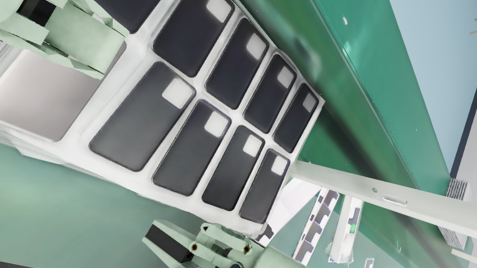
Estimate the physical length of the dark grey phone case at [143, 119] from the picture. [m] Leave out the unit. 0.171
